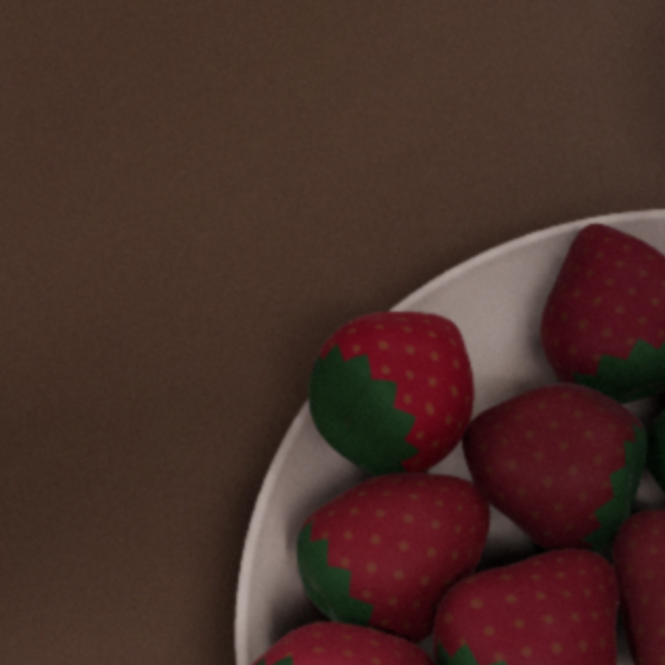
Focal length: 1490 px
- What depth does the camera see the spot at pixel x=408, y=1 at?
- 40.1 centimeters
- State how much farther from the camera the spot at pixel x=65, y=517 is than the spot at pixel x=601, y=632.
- 6.1 centimeters
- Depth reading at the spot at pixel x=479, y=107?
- 38.0 centimeters
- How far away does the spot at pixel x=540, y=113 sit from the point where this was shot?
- 37.7 centimeters
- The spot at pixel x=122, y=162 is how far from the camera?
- 38.5 centimeters
